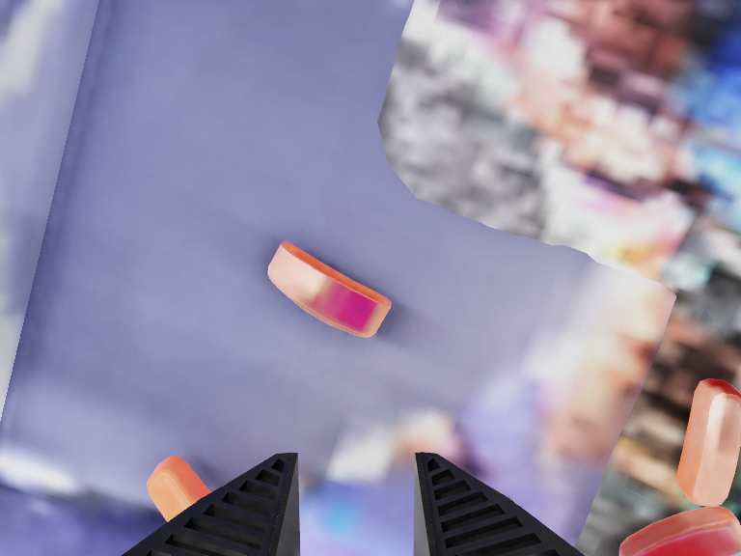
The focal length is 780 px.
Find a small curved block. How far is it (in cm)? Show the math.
Pixel: (336, 296)
Edge pixels: (271, 262), (380, 324)
Apparent span = sqrt((380 - 271)**2 + (324 - 262)**2) = 125 px
True span ~ 3.3 cm
Depth = focal length * true span / apparent span = 780 * 3.3 / 125 = 20.6 cm
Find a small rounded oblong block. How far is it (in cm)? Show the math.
Pixel: (714, 455)
Edge pixels: (699, 504), (725, 381)
Apparent span = sqrt((725 - 699)**2 + (504 - 381)**2) = 126 px
True span ~ 3.4 cm
Depth = focal length * true span / apparent span = 780 * 3.4 / 126 = 21.0 cm
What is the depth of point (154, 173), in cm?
21.4
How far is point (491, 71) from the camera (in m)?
0.198
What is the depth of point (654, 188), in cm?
20.1
